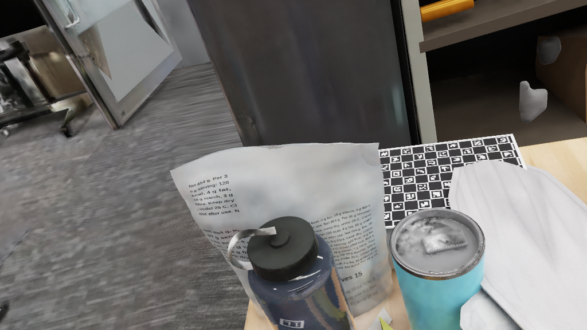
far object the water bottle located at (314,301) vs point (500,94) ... Point (500,94).
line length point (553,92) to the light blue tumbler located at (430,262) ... 1.060 m.
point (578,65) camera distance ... 1.048 m.
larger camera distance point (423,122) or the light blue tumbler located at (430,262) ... Point (423,122).
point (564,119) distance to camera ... 1.137 m.
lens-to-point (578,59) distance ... 1.043 m.
